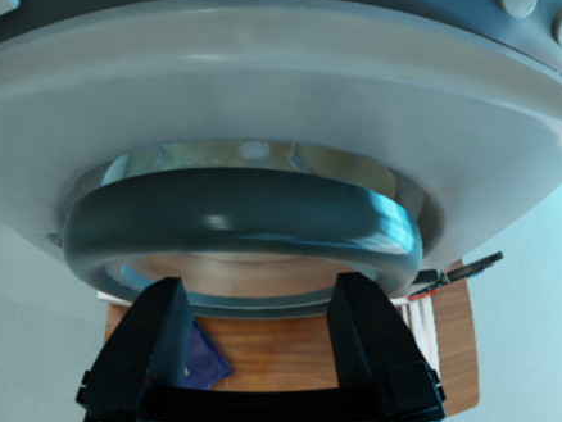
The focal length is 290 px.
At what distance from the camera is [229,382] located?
13.61 inches

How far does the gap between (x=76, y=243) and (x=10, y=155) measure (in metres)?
0.050

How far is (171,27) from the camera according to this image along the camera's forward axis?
62mm

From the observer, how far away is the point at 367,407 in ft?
0.191

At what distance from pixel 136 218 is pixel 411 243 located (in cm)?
11.7

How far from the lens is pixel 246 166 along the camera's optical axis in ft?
0.933

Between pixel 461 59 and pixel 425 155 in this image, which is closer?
pixel 461 59

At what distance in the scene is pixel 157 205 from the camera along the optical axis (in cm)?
9.1

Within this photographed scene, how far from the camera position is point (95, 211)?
0.098m

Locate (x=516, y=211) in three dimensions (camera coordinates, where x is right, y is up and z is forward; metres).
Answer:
(0.154, -0.002, 0.144)

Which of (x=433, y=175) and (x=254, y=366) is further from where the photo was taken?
(x=254, y=366)

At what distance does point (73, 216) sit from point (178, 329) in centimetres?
7.7

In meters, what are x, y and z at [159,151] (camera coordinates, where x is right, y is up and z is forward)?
(-0.113, 0.055, 0.248)

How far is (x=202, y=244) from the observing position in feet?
0.305

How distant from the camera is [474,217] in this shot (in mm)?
147

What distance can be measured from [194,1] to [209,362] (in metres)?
0.392

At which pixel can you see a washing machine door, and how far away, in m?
(253,250), 0.098 m

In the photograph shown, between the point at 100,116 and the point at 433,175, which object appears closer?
the point at 100,116
